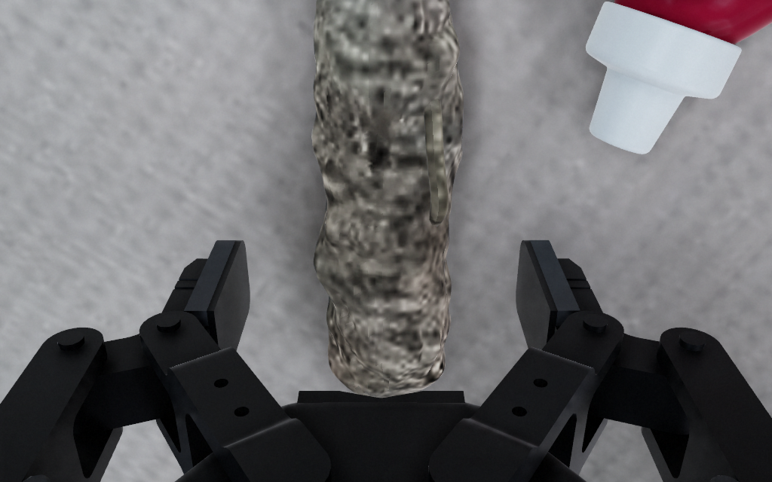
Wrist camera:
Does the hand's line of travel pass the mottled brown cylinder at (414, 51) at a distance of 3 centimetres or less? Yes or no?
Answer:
no
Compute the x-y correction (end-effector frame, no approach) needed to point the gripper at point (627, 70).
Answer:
6.5 centimetres right and 5.0 centimetres up
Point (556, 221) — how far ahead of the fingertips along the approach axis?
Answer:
about 4.9 centimetres
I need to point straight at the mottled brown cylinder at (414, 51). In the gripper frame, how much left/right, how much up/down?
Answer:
0.8 centimetres right and 5.5 centimetres up
